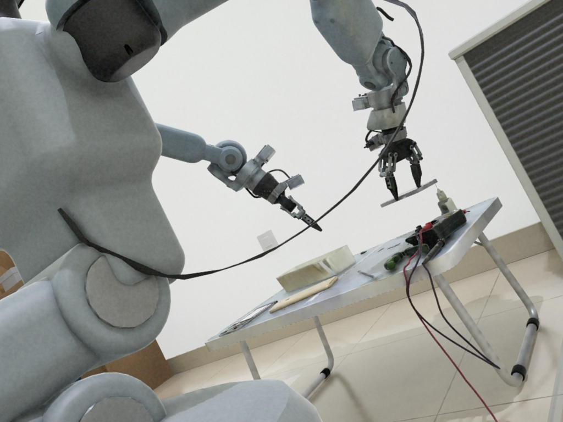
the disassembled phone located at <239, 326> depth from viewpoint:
39.1in
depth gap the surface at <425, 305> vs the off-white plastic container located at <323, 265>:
15.5in
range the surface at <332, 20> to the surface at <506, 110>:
17.5in
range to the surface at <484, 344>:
29.6in
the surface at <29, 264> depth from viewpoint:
25.3in
